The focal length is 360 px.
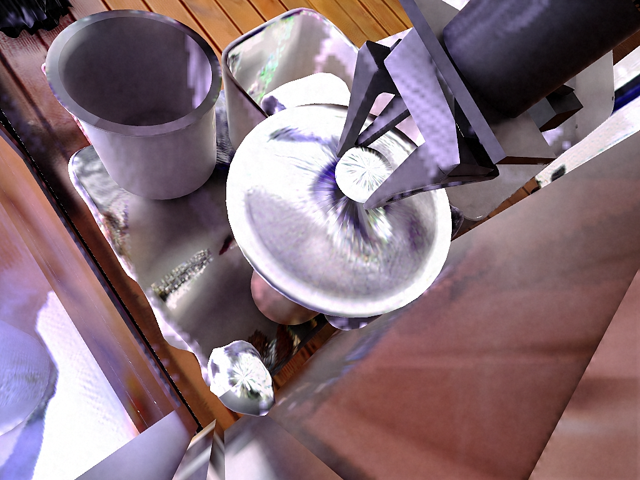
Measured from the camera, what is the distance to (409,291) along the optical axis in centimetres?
26.3

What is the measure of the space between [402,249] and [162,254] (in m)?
0.391

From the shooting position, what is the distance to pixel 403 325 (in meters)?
0.403

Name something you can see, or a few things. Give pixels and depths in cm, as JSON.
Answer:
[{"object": "pot", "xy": [124, 83], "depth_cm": 51.6}]

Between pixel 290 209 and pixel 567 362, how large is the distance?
177 mm

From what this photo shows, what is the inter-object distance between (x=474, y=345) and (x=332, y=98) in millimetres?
454

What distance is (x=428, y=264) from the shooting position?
276 mm

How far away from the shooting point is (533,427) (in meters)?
0.138

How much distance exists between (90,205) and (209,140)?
21.2cm

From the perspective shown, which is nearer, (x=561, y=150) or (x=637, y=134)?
(x=637, y=134)

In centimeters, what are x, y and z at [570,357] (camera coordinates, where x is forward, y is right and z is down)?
(15.5, 10.9, 5.1)

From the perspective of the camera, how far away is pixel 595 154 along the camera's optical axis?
0.931m

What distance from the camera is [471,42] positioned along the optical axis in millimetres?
152

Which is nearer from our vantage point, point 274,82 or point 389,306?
point 389,306

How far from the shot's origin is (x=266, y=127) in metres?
0.282

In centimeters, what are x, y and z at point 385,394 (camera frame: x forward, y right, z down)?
(27.8, 5.2, 12.0)

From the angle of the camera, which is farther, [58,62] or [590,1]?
[58,62]

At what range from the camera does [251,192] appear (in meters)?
0.257
